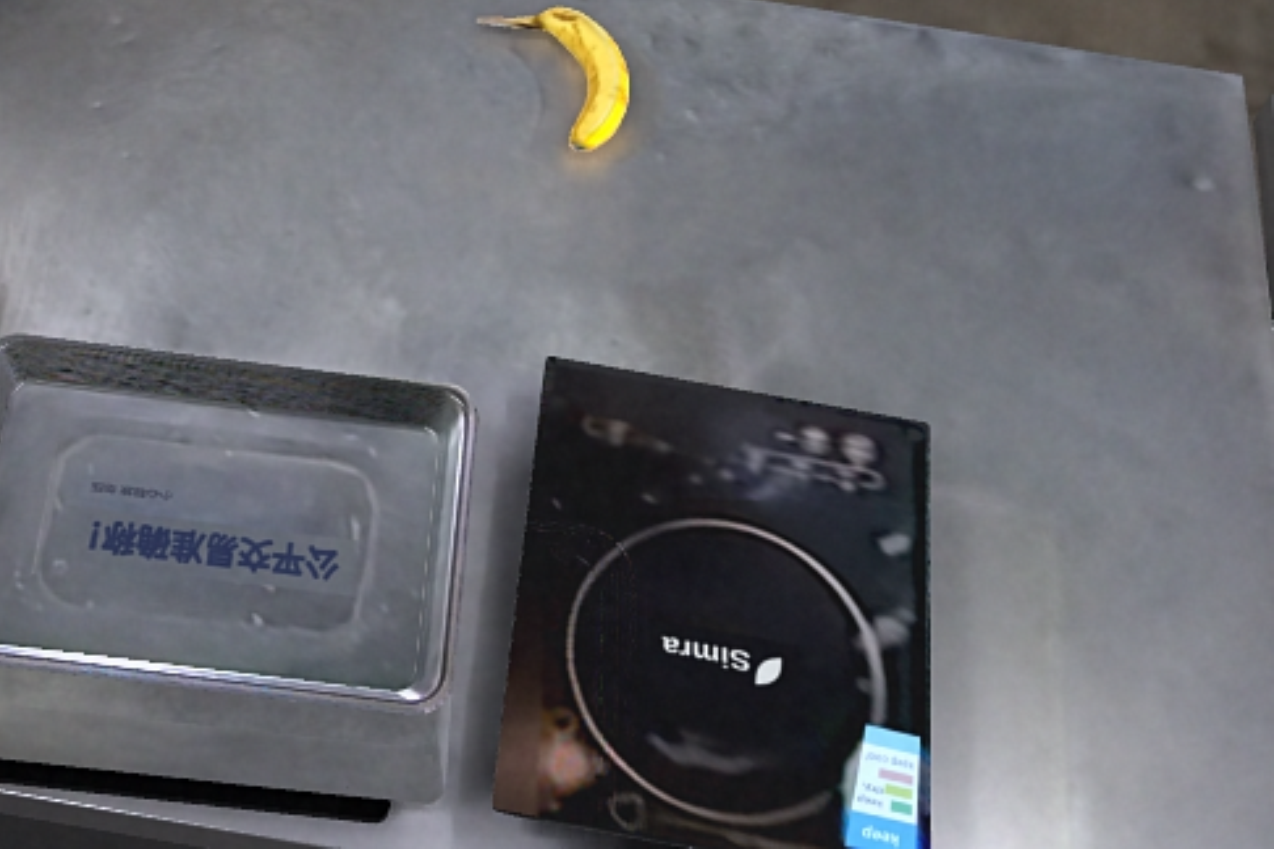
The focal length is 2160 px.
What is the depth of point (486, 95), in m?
1.809
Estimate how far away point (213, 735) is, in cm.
137.2
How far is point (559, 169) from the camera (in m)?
1.771
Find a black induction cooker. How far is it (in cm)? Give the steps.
Location: (764, 656)
Edges: (516, 589), (930, 639)
Size in the image = sqrt((930 - 516)**2 + (639 - 589)**2) = 417 px
Actual size ~ 28.7 cm
Depth = focal length * actual size / size in the image = 2160 * 28.7 / 417 = 148.7 cm
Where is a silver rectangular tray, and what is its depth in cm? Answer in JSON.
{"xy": [53, 514], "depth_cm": 141.6}
